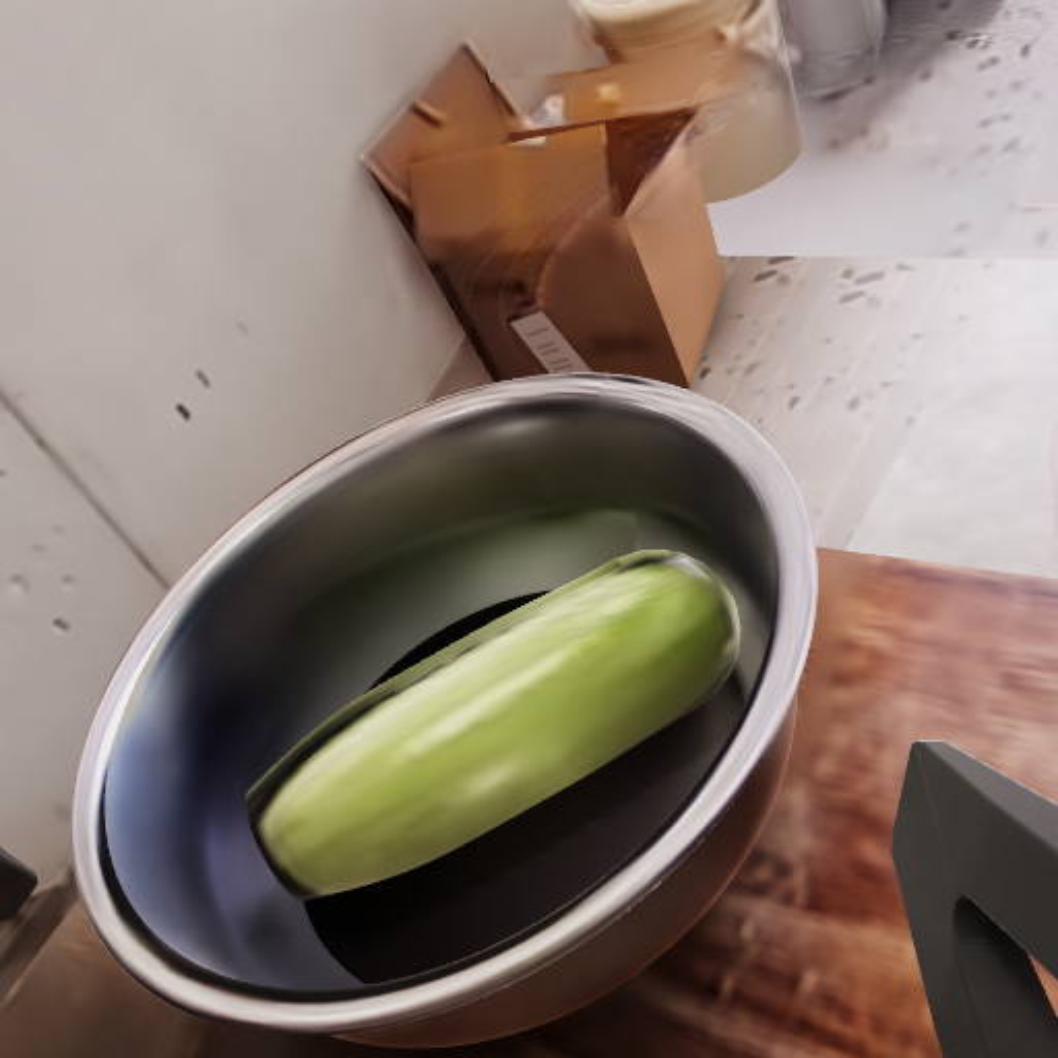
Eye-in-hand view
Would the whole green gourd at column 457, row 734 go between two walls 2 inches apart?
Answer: No.
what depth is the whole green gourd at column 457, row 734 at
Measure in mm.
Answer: 410
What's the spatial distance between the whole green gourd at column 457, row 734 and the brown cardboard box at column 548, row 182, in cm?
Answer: 133.4
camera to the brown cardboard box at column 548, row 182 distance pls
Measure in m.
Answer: 1.634
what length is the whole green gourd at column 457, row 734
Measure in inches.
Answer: 7.2
